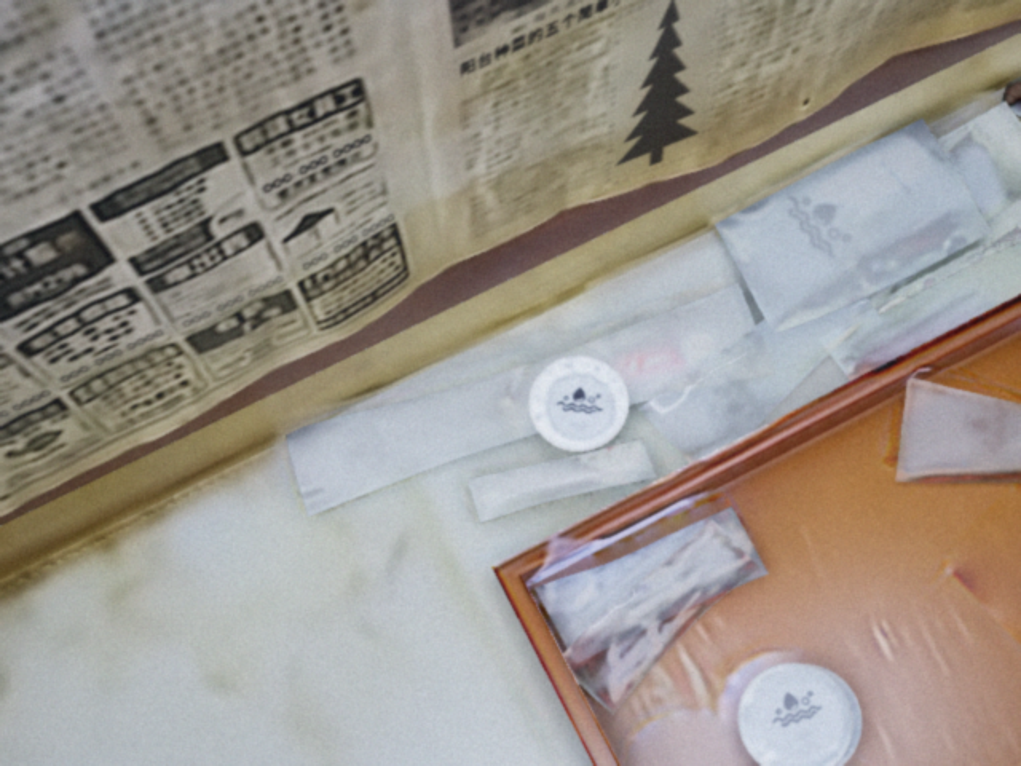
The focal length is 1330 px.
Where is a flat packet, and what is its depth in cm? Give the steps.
Position in the image: (910, 222)
Opposite edges: (746, 285), (960, 172)
Span in the image = sqrt((960 - 746)**2 + (285 - 172)**2) = 242 px
Physical span ~ 10.7 cm
Distance = focal length * physical span / span in the image = 1330 * 10.7 / 242 = 58.8 cm
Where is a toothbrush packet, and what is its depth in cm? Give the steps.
Position in the image: (463, 428)
Opposite edges: (295, 475), (752, 318)
Span in the image = sqrt((752 - 295)**2 + (475 - 318)**2) = 483 px
Physical span ~ 20.9 cm
Distance = focal length * physical span / span in the image = 1330 * 20.9 / 483 = 57.6 cm
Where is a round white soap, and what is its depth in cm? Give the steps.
Position in the image: (559, 401)
Opposite edges: (528, 402), (628, 402)
Span in the image = 628 - 528 = 100 px
Physical span ~ 4.2 cm
Distance = focal length * physical span / span in the image = 1330 * 4.2 / 100 = 55.9 cm
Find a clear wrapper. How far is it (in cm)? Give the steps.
Position in the image: (629, 632)
Opposite edges: (583, 686), (732, 539)
Span in the image = sqrt((732 - 583)**2 + (686 - 539)**2) = 209 px
Physical span ~ 8.4 cm
Distance = focal length * physical span / span in the image = 1330 * 8.4 / 209 = 53.5 cm
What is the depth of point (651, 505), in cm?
53.5
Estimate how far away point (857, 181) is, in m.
0.593
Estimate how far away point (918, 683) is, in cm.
52.6
